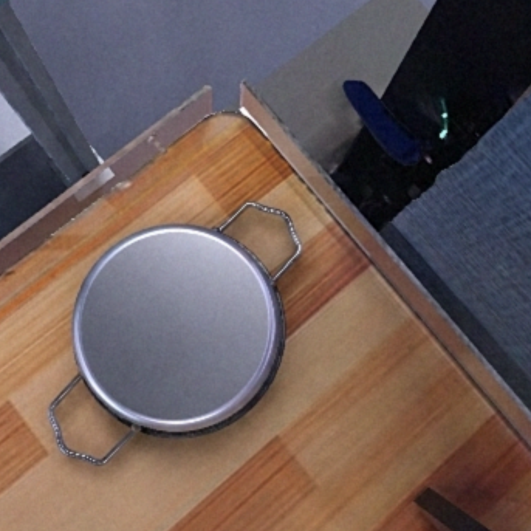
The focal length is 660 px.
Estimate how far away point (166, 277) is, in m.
0.282
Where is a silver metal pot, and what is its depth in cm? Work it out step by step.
Location: (146, 319)
Edge pixels: (144, 229), (205, 434)
Size in the image = sqrt((205 - 144)^2 + (434 - 229)^2) = 214 px
Real size ≈ 9.6 cm
Distance from the camera = focal length * real size / size in the image = 660 * 9.6 / 214 = 29.6 cm
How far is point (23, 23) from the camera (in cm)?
89.1
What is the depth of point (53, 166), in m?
0.769
